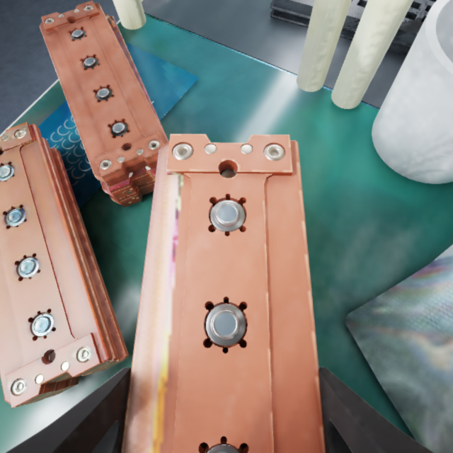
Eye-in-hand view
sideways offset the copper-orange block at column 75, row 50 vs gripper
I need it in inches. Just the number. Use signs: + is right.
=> -5.4
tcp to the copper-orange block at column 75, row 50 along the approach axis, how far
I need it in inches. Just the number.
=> 8.6
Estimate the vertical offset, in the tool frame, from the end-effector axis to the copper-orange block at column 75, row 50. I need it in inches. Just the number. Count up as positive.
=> +5.9
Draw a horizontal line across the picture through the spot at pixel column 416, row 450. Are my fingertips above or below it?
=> above
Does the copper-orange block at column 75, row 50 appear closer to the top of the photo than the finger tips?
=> yes
